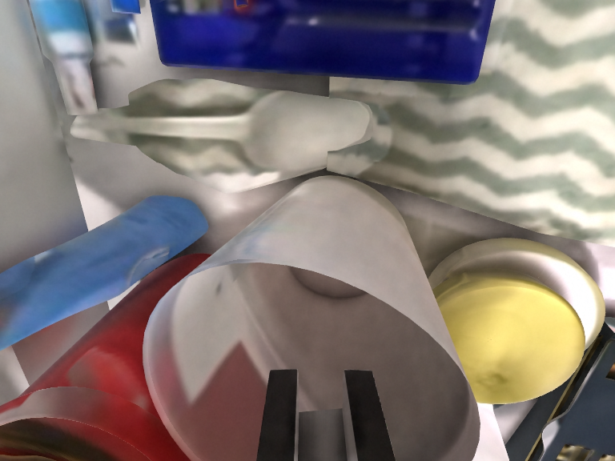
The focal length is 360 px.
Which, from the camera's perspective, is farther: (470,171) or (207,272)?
(470,171)

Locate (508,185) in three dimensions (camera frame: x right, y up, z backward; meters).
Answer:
(0.083, 0.019, -0.148)

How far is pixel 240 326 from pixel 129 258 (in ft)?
0.216

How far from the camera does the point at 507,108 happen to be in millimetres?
136

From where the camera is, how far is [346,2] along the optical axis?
0.128 m

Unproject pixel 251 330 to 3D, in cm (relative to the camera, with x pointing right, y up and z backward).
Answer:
(-2.3, -4.1, -14.6)

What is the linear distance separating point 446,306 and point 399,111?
8.3 centimetres

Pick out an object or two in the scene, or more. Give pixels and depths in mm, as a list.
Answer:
- small glue bottle (73,62): 151 mm

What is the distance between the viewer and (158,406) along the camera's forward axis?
0.098m

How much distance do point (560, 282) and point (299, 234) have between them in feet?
0.434

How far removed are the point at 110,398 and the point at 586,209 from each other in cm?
18.7

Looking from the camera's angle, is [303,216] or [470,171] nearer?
[303,216]

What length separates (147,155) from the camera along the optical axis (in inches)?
7.01

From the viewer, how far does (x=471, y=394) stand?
3.22 inches

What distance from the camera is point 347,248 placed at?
0.086 m

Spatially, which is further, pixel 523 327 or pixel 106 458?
pixel 523 327

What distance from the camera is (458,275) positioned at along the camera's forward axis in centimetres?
15.9

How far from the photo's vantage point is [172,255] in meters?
0.176
